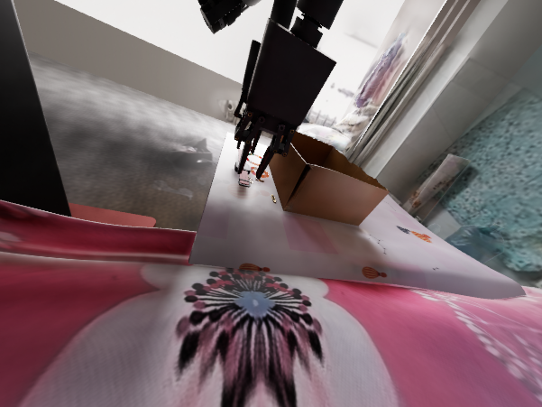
the brown cardboard box at [339, 188] compared to the spot at pixel [323, 69], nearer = the spot at pixel [323, 69]
lens-to-spot at pixel [64, 209] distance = 48 cm
depth to the spot at pixel [299, 89] = 24 cm
